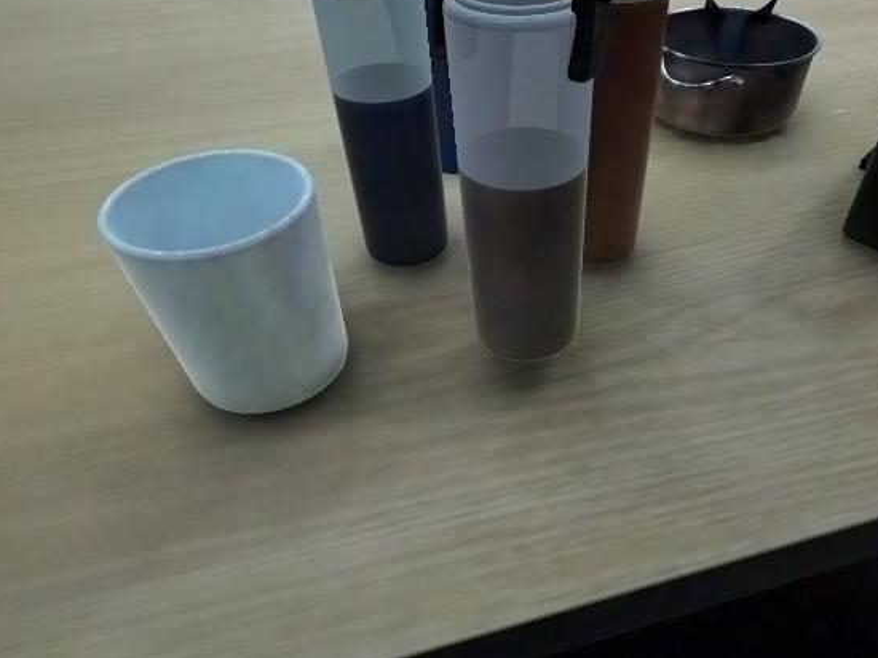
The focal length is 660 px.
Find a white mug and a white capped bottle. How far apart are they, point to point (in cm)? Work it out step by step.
White mug: at (245, 320), depth ≈ 25.1 cm
White capped bottle: at (379, 40), depth ≈ 28.1 cm
Gap in the image plane ≈ 13.0 cm
Depth gap = 28.1 - 25.1 = 3.0 cm
Straight-line distance = √(gap in the image plane² + depth gap²) = √(13.0² + 3.0²) = 13.3 cm
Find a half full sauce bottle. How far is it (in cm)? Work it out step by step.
Location: (527, 294)
Opposite edges: (458, 176), (587, 164)
Apparent size = √((587 - 458)² + (176 - 164)²) = 130 px
Physical size ≈ 4.7 cm
Distance = focal length × physical size / apparent size = 660 × 4.7 / 130 = 23.9 cm
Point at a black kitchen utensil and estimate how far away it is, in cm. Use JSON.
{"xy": [727, 51], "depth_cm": 48.3}
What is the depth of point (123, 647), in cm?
22.2
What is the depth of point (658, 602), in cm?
25.1
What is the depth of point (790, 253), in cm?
37.9
